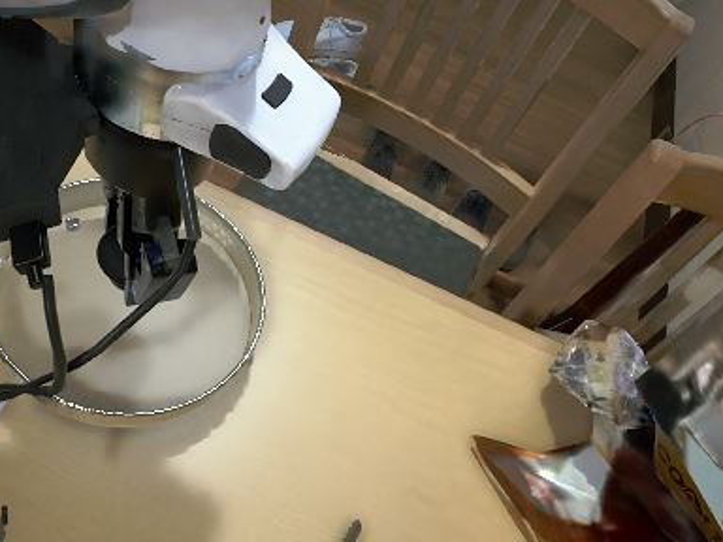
For my depth test, please say which of pixel x=433, y=522 and the chair located at x=407, y=238 is the farther object.
=> The chair located at x=407, y=238
pixel x=490, y=318 or pixel x=128, y=324 nearer to camera
=> Pixel x=128, y=324
Need depth of pixel x=477, y=81 from the camera.
=> 214.5 cm
What's the camera's distance to pixel x=260, y=211?
=> 65.4 cm
Pixel x=223, y=81 and pixel x=473, y=194: which one is nearer to the camera?
=> Pixel x=223, y=81
Could you work out the distance between the chair located at x=407, y=238 and pixel x=477, y=81?
=> 121.0 cm
distance pixel x=433, y=522 and pixel x=260, y=211
=> 30.6 cm
